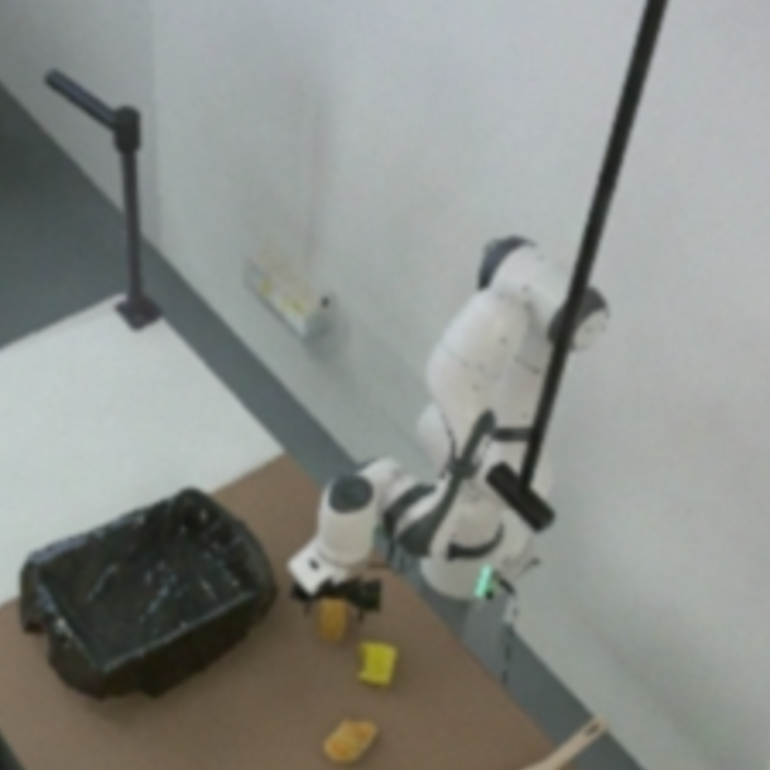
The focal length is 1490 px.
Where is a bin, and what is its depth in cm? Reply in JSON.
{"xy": [159, 573], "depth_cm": 251.1}
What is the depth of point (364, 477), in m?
2.276
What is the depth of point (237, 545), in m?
2.524
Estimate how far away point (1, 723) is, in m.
2.412
